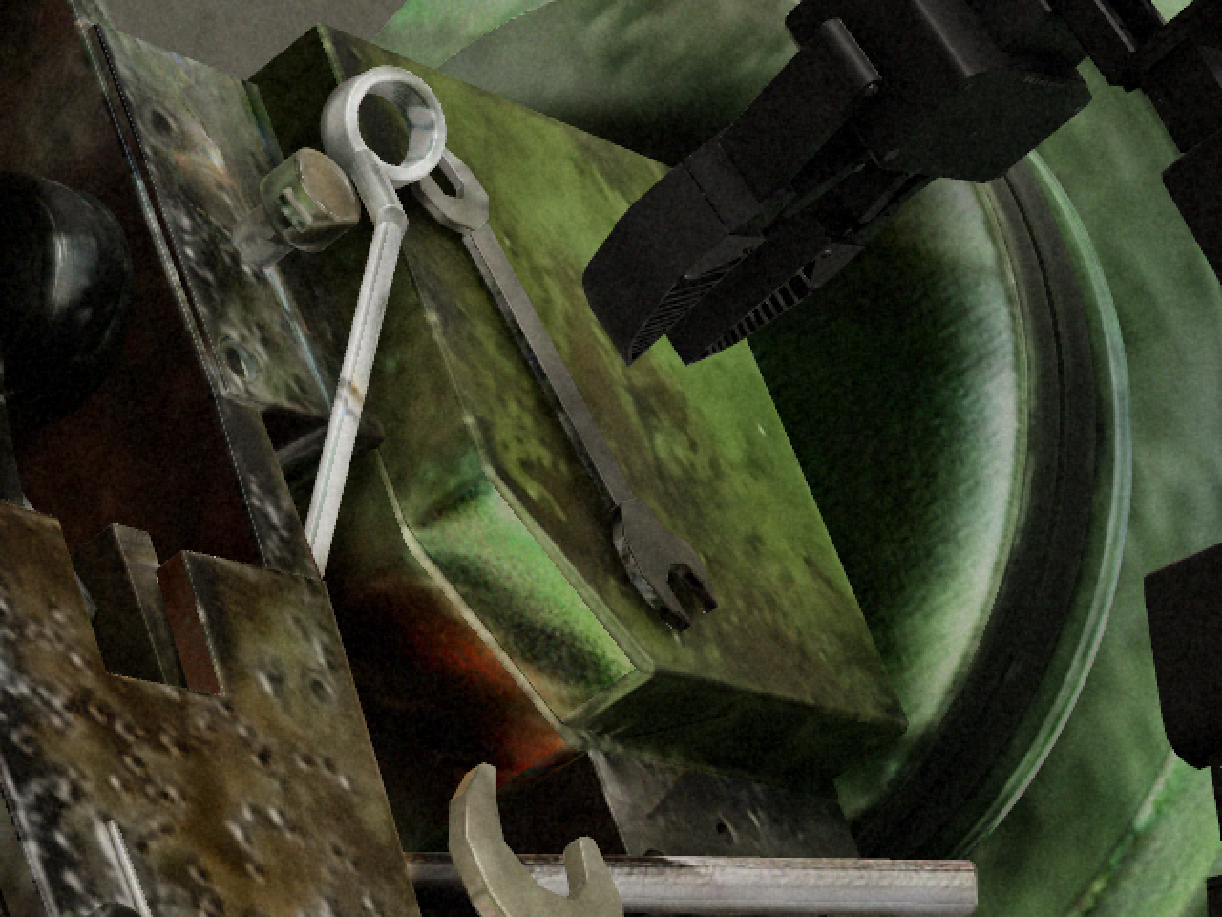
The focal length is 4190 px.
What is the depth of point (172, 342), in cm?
121.3
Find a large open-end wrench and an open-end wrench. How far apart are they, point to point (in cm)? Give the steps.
Large open-end wrench: pixel (476, 843), depth ≈ 104.2 cm
Open-end wrench: pixel (636, 524), depth ≈ 126.5 cm
Difference in the image plane ≈ 8.6 cm
Depth difference = 126.5 - 104.2 = 22.3 cm
Straight-line distance = √(difference in the image plane² + depth difference²) = √(8.6² + 22.3²) = 23.9 cm
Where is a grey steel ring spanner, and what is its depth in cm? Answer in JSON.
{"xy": [337, 127], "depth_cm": 125.5}
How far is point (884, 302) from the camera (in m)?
1.395
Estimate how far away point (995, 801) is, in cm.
140.4
